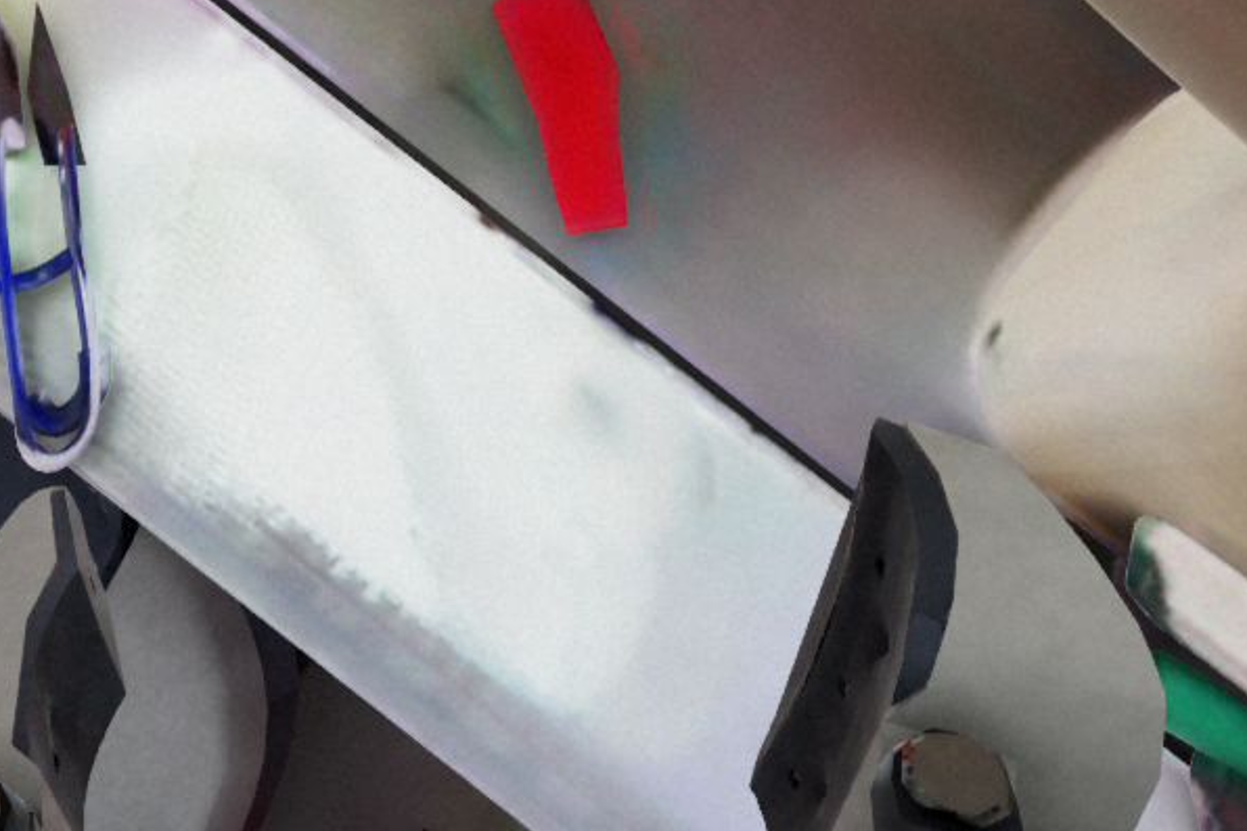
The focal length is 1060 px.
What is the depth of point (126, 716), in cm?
65.5
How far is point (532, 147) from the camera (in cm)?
27.3
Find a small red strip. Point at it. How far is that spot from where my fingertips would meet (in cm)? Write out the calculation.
Where the fingertips would meet: pixel (458, 491), depth ~ 13.1 cm
Small red strip: pixel (565, 32), depth ~ 27.0 cm
Forward = object depth - fingertip depth = 27.0 - 13.1 = 13.9 cm
Right of the fingertips ~ 1.9 cm
Down from the fingertips ~ -11.3 cm
Total distance = sqrt(forward**2 + right**2 + down**2) = sqrt(13.9**2 + 1.9**2 + (-11.3)**2) = 18.0 cm
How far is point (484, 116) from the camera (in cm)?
27.3
